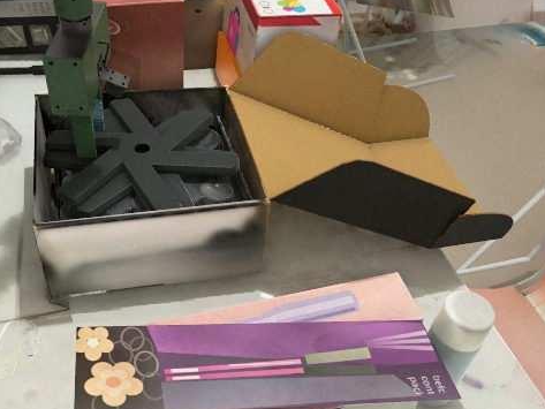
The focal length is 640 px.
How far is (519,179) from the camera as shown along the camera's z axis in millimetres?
2220

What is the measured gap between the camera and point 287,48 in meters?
0.94

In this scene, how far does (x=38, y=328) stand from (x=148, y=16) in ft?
1.44

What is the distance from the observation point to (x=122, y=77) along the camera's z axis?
78.6 cm

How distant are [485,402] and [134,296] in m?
0.44

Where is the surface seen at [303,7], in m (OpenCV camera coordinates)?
(0.047, -0.296, 0.957)

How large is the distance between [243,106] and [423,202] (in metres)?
0.30

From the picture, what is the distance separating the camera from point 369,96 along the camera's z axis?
3.404ft

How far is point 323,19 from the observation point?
3.121ft

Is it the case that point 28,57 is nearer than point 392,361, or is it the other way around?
point 392,361

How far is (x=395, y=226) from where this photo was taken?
849mm

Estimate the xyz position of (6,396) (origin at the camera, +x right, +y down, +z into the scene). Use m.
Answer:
(-0.287, 0.208, 0.685)

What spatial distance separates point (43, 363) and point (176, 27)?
0.48m

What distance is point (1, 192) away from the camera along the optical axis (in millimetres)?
905

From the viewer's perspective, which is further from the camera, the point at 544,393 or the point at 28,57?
the point at 544,393

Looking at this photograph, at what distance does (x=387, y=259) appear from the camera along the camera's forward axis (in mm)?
904

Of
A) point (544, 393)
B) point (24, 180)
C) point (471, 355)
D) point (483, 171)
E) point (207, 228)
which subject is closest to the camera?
point (471, 355)
